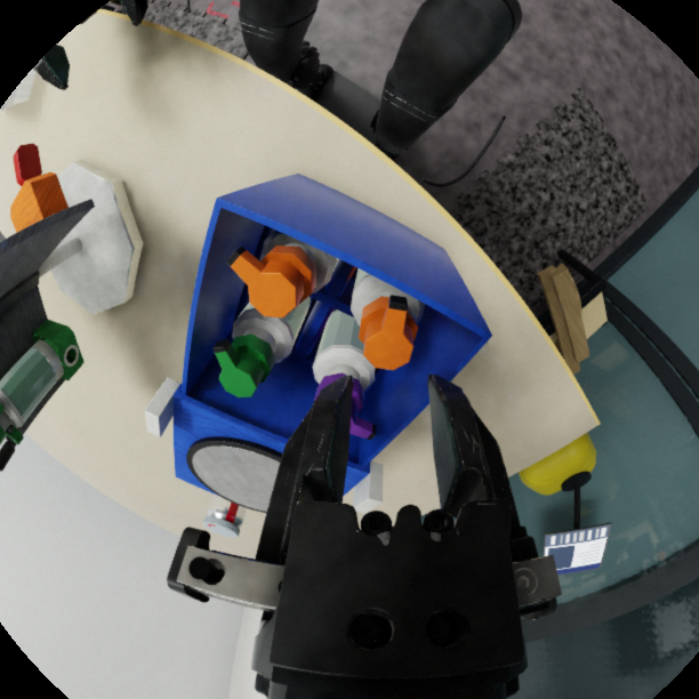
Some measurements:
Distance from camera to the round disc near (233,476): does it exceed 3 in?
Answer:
yes
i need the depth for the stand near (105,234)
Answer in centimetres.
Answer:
20.2 cm
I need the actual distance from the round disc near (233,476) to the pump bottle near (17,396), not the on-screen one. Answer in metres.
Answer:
0.194 m
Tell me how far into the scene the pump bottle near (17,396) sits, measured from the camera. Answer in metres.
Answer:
0.134 m
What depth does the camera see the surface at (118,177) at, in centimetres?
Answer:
18.7 cm
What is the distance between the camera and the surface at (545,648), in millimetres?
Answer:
360 mm
